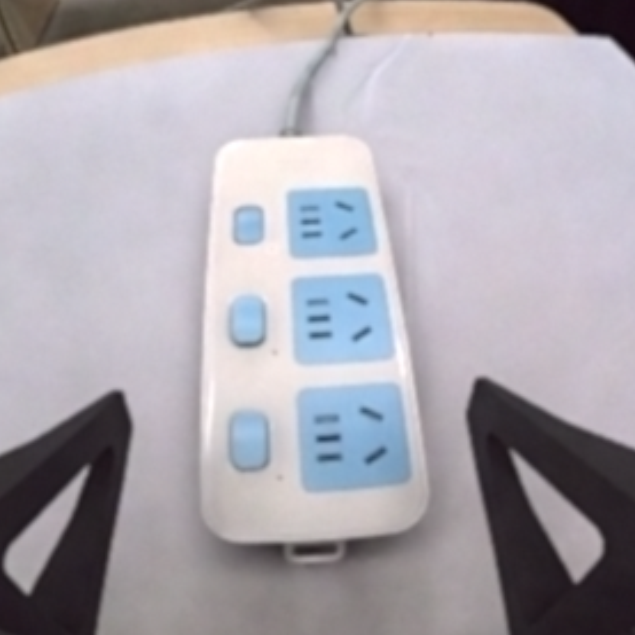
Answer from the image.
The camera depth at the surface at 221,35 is 33.7 cm.
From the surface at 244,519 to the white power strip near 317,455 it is 3.0 cm.
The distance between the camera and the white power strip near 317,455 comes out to 14.4 cm.
